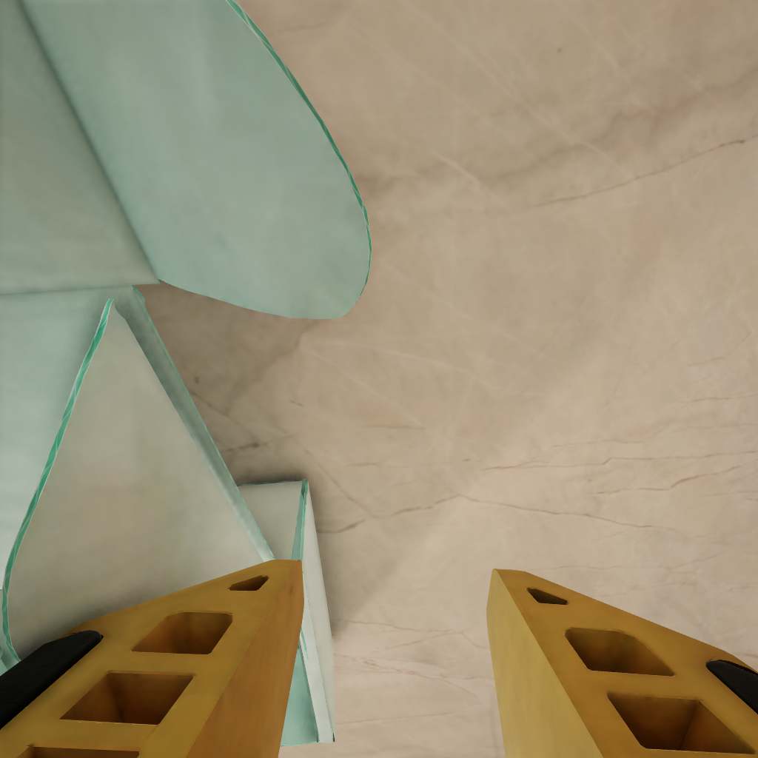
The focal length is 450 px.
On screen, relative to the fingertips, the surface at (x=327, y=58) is higher.
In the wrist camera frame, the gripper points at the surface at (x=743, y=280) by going up.
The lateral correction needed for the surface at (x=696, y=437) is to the right.
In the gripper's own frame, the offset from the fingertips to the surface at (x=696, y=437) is 4.7 inches right, 0.6 inches down and 3.7 inches forward.
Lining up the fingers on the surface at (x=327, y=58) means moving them 0.7 inches left and 4.1 inches up.
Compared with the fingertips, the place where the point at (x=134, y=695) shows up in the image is lower.
